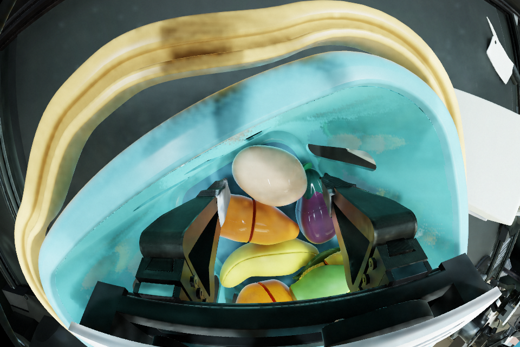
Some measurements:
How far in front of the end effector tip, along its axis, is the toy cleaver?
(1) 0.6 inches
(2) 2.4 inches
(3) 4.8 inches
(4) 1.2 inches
3
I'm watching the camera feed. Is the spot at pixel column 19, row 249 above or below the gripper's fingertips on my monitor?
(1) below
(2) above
1
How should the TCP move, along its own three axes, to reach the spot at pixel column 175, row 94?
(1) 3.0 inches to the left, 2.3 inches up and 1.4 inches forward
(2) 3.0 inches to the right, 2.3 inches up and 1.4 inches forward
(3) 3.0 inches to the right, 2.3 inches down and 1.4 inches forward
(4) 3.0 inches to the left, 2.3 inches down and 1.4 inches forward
1
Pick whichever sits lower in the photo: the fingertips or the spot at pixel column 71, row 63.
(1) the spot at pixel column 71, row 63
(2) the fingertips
2
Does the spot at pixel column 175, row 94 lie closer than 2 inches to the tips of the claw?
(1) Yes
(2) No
2
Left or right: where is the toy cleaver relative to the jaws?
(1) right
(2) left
1
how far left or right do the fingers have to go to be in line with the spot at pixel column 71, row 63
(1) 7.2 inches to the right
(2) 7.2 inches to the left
2
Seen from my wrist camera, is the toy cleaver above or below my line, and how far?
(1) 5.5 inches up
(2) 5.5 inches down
1
